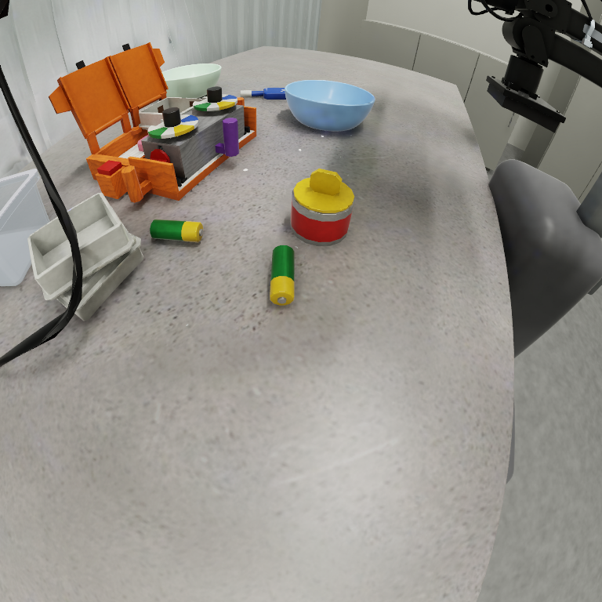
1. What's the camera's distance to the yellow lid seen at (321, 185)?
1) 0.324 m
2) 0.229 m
2) 0.229 m
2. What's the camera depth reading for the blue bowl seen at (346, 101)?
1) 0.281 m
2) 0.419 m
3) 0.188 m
2) 0.419 m
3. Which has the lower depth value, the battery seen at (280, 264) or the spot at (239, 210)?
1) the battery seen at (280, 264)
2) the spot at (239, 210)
1) the battery seen at (280, 264)
